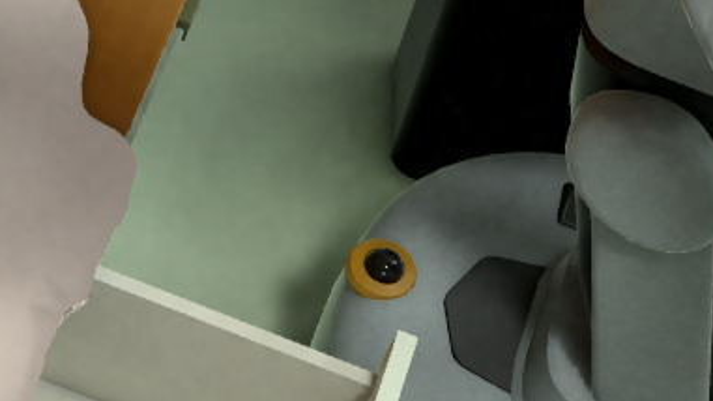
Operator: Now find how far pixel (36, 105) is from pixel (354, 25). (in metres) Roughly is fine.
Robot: around 0.9 m
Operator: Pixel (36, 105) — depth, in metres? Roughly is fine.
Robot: around 2.2 m
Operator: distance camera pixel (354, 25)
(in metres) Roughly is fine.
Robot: around 3.1 m
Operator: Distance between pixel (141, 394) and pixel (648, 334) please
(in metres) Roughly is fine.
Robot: around 0.5 m
